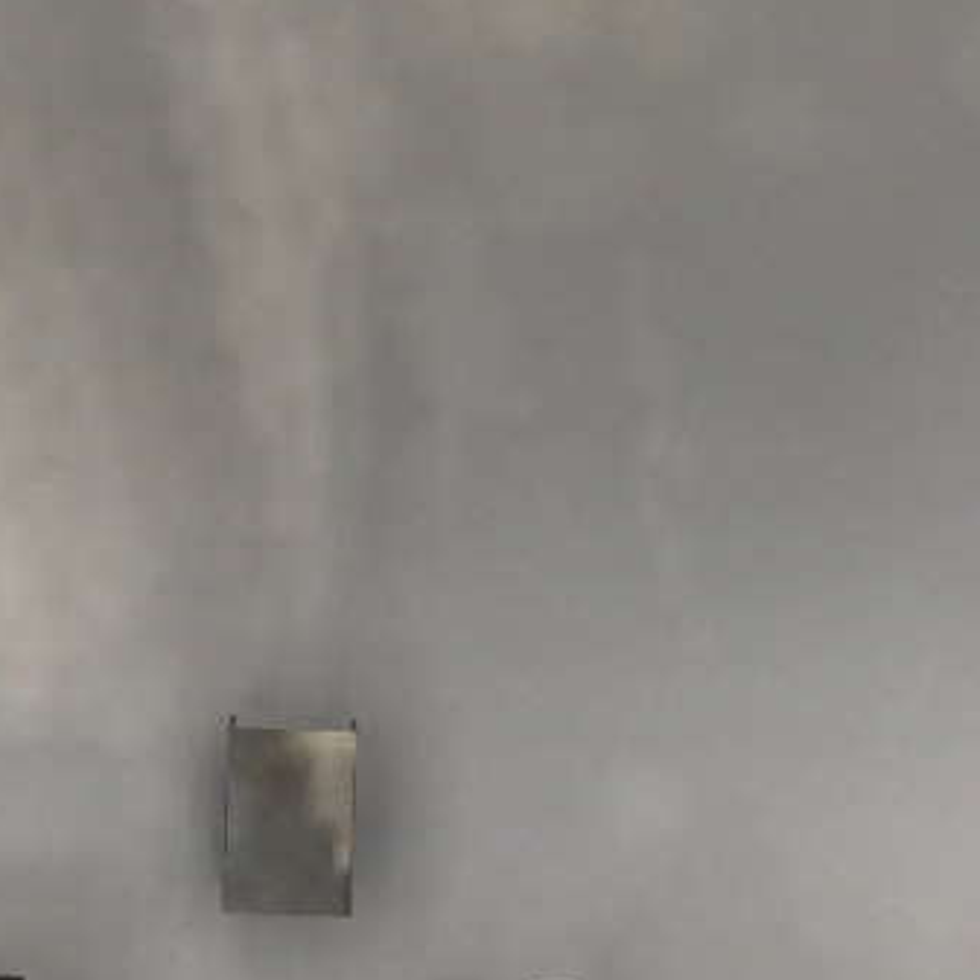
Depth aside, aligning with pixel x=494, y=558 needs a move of 15 mm right and 15 mm up.
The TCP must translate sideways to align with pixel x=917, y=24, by 45 mm right.
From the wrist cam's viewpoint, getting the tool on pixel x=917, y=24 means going up.
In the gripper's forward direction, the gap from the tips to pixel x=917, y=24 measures 47 mm.
